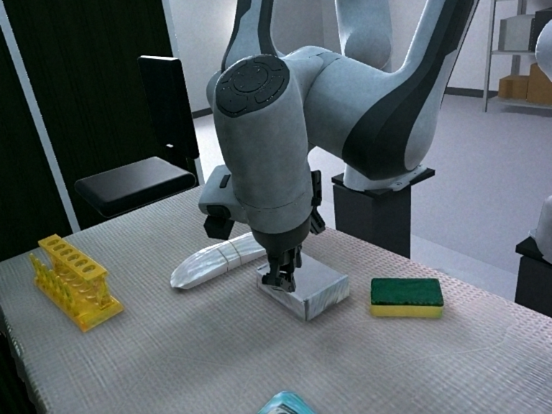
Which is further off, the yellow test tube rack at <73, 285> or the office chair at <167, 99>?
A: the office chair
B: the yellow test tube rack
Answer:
A
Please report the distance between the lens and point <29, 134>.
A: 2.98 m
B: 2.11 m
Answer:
B
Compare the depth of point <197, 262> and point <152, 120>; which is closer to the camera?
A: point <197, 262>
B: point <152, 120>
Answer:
A
